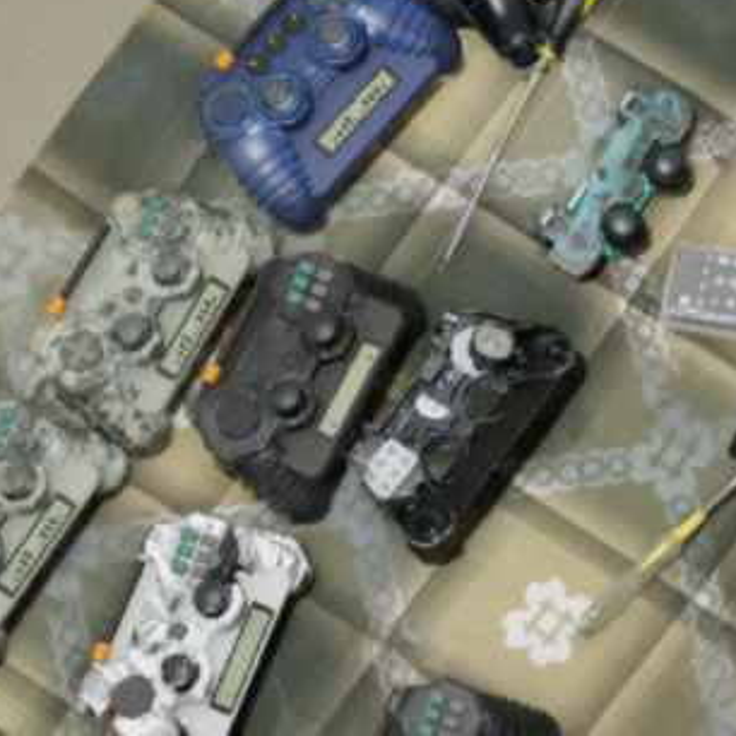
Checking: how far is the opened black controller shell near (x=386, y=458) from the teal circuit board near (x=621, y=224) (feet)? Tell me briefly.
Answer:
About 0.7 ft.
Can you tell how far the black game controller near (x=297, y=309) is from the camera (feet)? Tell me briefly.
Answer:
Close to 8.7 ft.
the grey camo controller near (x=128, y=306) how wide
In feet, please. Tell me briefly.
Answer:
0.3 ft
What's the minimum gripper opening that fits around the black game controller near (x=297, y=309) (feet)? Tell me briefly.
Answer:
Looks like 0.3 ft.
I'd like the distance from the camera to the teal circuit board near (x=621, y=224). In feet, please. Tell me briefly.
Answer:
Maybe 8.8 ft.
